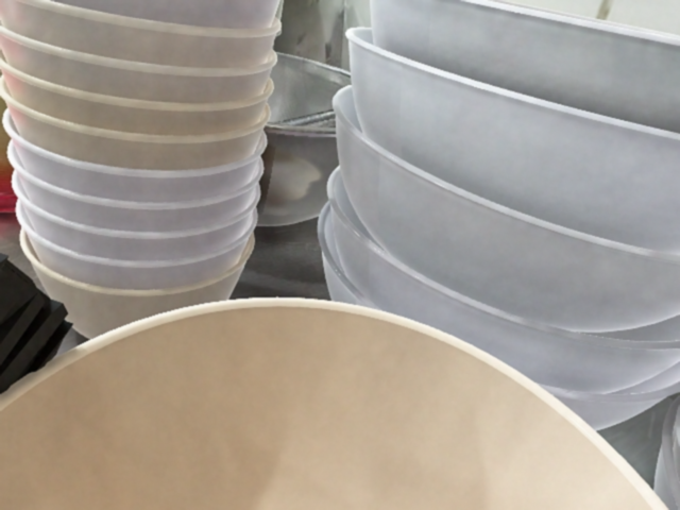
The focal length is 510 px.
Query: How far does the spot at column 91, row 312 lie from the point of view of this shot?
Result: 18.9 centimetres
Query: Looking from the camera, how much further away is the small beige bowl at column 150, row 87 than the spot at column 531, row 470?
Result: 6.5 centimetres
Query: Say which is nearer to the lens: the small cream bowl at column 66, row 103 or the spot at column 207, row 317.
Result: The spot at column 207, row 317
